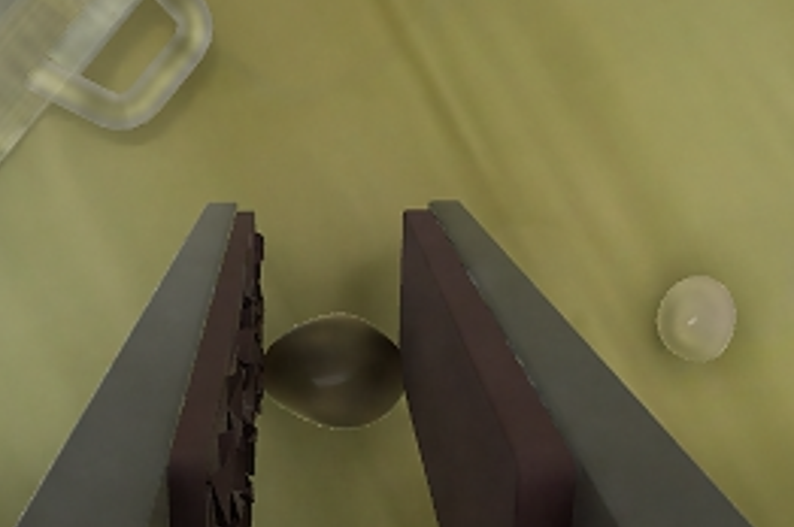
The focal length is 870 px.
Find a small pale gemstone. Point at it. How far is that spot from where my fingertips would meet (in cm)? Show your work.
Where the fingertips would meet: at (332, 290), depth ≈ 9.9 cm
Small pale gemstone: at (695, 328), depth ≈ 13.4 cm
Forward = object depth - fingertip depth = 13.4 - 9.9 = 3.5 cm
Right of the fingertips ≈ 5.7 cm
Down from the fingertips ≈ 0.7 cm
Straight-line distance = sqrt(forward^2 + right^2 + down^2) = sqrt(3.5^2 + 5.7^2 + 0.7^2) = 6.7 cm
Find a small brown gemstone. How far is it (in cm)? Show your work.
Location: (362, 367)
Edge pixels: (333, 314), (333, 429)
Apparent span = 429 - 314 = 115 px
Physical span ≈ 1.3 cm
Depth = focal length * physical span / apparent span = 870 * 1.3 / 115 = 9.8 cm
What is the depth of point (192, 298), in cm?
6.7
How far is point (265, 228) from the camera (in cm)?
14.3
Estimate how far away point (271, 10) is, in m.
0.148
